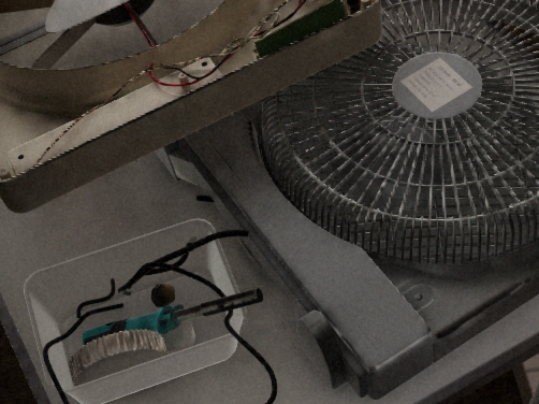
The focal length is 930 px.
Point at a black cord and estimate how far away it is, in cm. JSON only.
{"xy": [202, 241], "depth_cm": 81.4}
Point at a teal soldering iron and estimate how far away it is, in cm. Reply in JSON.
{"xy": [172, 316], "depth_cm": 80.2}
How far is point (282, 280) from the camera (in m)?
0.793
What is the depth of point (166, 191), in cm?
93.6
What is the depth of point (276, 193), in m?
0.829
